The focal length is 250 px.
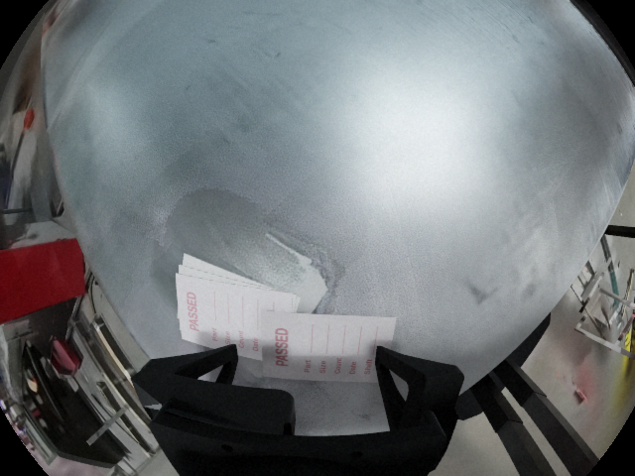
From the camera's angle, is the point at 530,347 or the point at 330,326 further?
the point at 530,347

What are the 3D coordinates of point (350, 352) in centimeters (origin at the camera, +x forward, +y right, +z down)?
(15.8, 2.3, 7.9)

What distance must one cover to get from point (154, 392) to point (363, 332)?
12.9 cm

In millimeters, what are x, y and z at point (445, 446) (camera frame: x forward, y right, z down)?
(80, 64, 103)

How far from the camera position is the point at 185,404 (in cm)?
6.9

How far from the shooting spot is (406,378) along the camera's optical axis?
0.334 feet

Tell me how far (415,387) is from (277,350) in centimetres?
9.9

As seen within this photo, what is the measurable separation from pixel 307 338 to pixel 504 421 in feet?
2.113

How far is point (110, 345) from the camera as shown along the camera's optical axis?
1215 millimetres

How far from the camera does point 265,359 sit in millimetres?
160

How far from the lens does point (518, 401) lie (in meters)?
0.369

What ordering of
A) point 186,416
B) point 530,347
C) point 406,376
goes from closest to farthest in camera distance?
point 186,416
point 406,376
point 530,347

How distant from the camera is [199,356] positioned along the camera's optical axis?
0.110 metres

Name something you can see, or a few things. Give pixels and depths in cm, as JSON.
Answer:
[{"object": "paper label", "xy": [306, 334], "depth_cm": 15.7}]

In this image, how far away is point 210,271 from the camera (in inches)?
6.53

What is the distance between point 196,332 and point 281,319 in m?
0.076

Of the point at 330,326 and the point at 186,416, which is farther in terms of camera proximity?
the point at 330,326

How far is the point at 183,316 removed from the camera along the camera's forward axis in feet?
0.562
